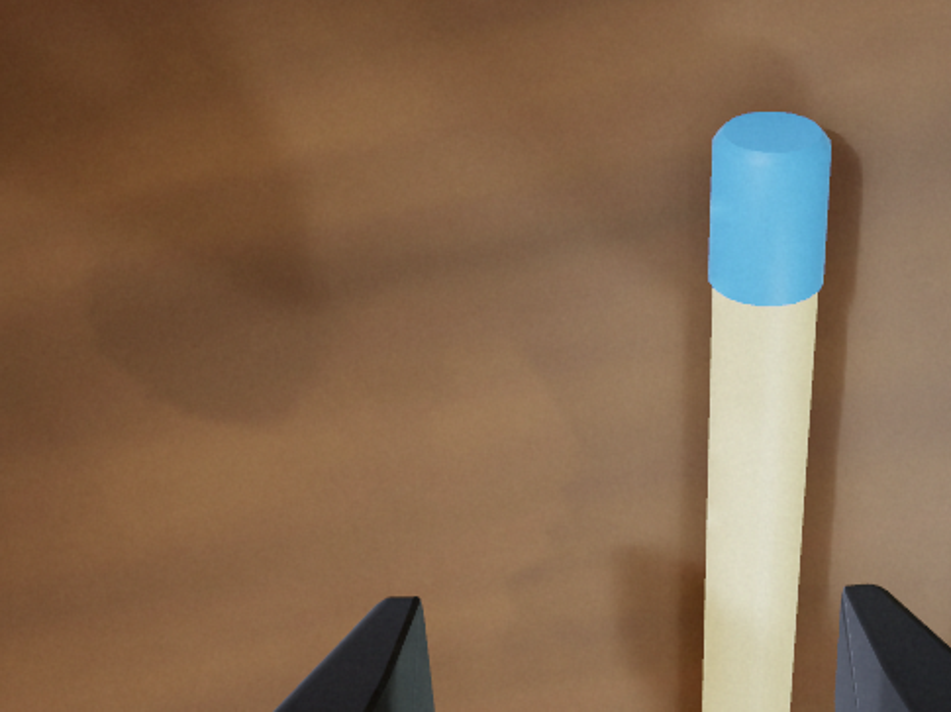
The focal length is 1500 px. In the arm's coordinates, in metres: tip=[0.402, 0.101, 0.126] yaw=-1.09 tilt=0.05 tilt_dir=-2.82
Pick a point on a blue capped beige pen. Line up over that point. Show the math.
Blue capped beige pen: at (753, 228)
Spot straight below the gripper: (628, 425)
Gap right in the image: about 0.011 m
Gap up in the image: about 0.027 m
Image right, in the arm's axes = (cos(yaw), sin(yaw)) = (cos(-1.09), sin(-1.09)) = (0.462, -0.887)
Image up, in the arm's axes = (-sin(yaw), cos(yaw)) = (0.887, 0.462)
Move = gap right * image right + gap up * image up = 0.011 * (0.462, -0.887) + 0.027 * (0.887, 0.462) = (0.029, 0.003) m
New position = tip + move = (0.402, 0.101) + (0.029, 0.003) = (0.431, 0.104) m
Distance to move = sqrt(0.029^2 + 0.003^2) = 0.029 m
Lined up before the move (within 0.02 m)? 0.029 >= 0.02, so no
